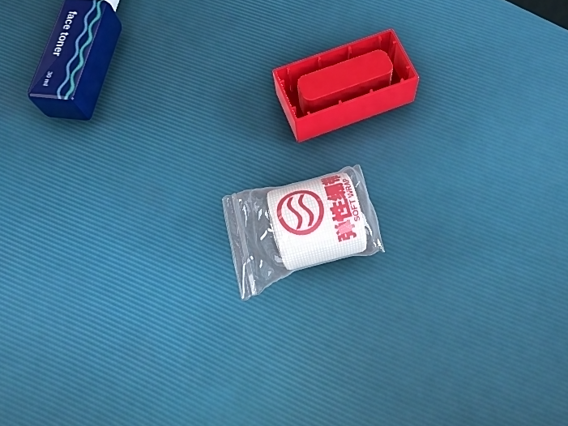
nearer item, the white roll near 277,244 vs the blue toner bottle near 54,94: The white roll.
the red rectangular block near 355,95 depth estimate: 27 centimeters.
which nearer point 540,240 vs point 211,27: Point 540,240.
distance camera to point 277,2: 31 centimeters.
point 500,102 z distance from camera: 27 centimeters.
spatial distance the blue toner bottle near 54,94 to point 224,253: 12 centimeters.
